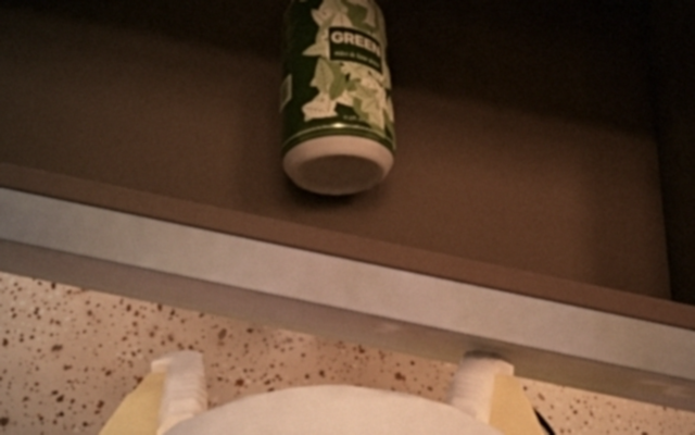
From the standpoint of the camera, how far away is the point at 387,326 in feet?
0.538

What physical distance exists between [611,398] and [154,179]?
3.236ft

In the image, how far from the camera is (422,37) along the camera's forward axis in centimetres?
32.0

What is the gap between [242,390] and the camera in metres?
0.813

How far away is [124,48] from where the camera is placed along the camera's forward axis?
0.958 ft

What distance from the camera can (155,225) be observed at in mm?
149

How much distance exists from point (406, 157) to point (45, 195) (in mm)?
201

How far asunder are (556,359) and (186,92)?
0.264m

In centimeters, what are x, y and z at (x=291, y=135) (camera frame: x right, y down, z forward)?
(-2.9, -4.3, 21.8)

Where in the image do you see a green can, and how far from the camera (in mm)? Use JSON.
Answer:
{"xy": [318, 135], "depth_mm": 210}

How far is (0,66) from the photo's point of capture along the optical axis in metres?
0.278

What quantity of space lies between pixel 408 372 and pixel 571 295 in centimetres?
75.4

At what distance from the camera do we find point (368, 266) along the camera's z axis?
151 millimetres

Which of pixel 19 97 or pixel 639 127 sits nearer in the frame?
pixel 19 97

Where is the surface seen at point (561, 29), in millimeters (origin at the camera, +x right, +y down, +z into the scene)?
(171, -149, 336)

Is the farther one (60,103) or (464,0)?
(464,0)

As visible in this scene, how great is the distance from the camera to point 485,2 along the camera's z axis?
0.338 m

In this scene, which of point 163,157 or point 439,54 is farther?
point 439,54
